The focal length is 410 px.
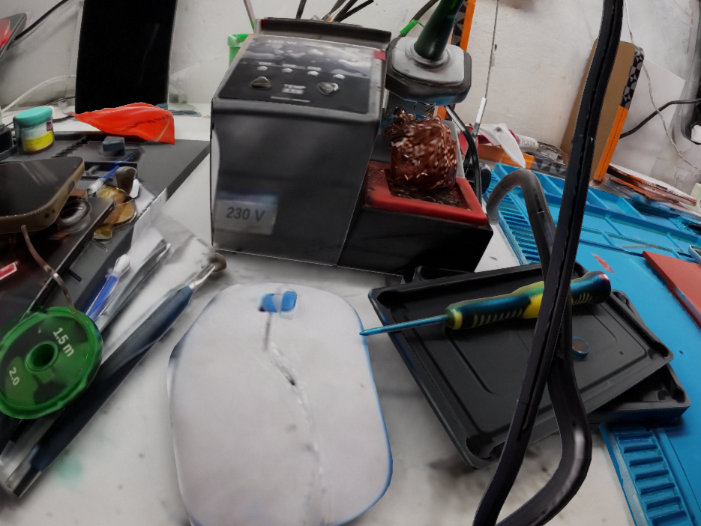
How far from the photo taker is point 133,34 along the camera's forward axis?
14.03 inches

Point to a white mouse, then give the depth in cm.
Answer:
(277, 440), 8.9 cm

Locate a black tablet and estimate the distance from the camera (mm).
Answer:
[143, 12], 348 mm

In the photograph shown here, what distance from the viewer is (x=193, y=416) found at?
9.8cm

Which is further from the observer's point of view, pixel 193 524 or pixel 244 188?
pixel 244 188

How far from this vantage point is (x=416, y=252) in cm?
19.3

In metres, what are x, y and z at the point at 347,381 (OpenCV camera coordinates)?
(-0.001, 0.034, 0.114)

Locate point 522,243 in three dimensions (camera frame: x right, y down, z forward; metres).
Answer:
(0.111, -0.014, 0.246)

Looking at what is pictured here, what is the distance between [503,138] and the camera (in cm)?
35.4

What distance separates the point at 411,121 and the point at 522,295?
0.329ft

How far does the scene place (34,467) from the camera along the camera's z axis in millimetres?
87

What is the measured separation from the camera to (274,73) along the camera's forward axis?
0.17 m

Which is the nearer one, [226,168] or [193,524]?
[193,524]

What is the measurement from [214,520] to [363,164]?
138mm

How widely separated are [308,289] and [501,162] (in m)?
0.32

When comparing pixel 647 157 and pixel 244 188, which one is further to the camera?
pixel 647 157

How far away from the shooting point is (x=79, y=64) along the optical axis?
1.185 ft

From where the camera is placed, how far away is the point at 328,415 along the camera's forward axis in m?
0.10

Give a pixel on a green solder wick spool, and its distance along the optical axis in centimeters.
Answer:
[23,367], 10.3 centimeters

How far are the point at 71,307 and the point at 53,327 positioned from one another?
11 mm
